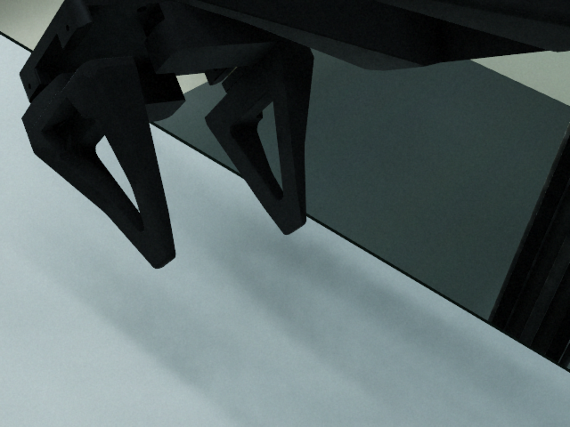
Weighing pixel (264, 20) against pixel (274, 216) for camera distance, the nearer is pixel (264, 20).
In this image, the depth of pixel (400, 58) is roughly 7.0 inches.
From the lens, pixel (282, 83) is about 14.5 inches away.
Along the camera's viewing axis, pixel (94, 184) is 13.6 inches out.
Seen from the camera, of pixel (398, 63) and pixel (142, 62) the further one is pixel (142, 62).
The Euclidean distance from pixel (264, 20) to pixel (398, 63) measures 1.5 inches.
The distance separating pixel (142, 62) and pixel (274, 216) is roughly 3.6 inches.
